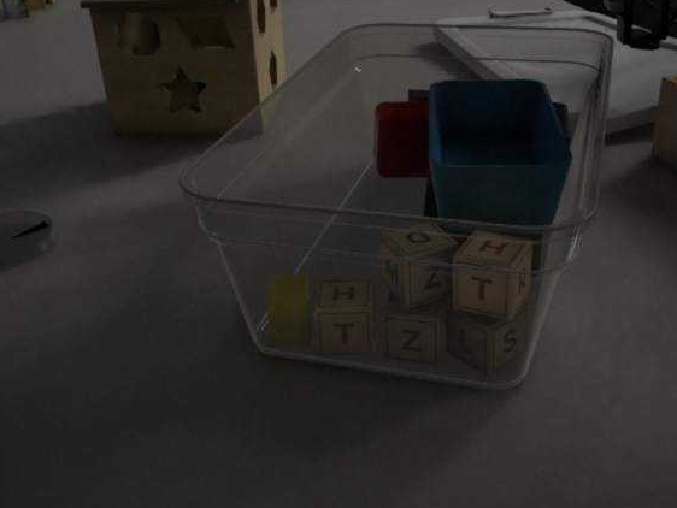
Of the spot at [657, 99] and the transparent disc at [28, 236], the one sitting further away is the spot at [657, 99].
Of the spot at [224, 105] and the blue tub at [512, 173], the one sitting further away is the spot at [224, 105].
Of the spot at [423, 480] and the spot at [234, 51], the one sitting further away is the spot at [234, 51].
